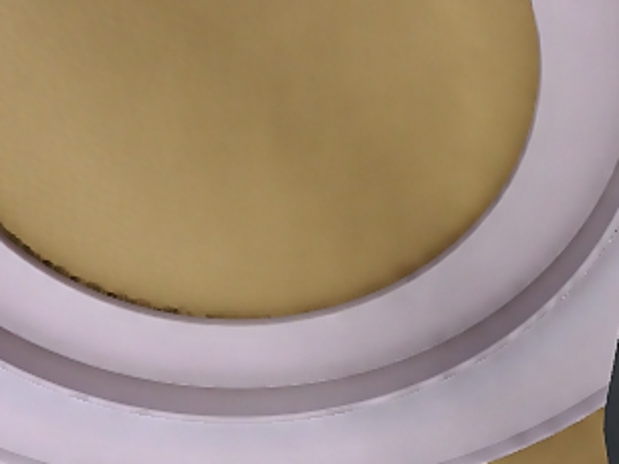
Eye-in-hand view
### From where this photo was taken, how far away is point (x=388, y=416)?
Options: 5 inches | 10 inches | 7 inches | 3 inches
10 inches

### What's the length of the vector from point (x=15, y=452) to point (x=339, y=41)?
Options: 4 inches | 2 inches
4 inches

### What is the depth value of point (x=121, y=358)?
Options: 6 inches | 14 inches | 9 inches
9 inches

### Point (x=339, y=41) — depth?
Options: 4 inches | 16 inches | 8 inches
8 inches

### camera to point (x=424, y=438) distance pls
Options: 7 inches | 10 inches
10 inches

